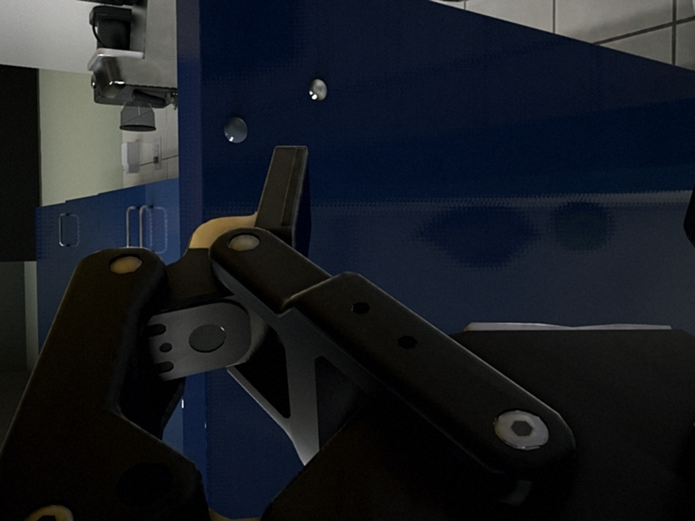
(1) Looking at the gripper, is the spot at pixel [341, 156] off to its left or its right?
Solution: left
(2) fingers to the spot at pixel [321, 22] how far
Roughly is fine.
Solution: 0.15 m
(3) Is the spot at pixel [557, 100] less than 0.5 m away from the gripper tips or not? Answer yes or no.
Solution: yes
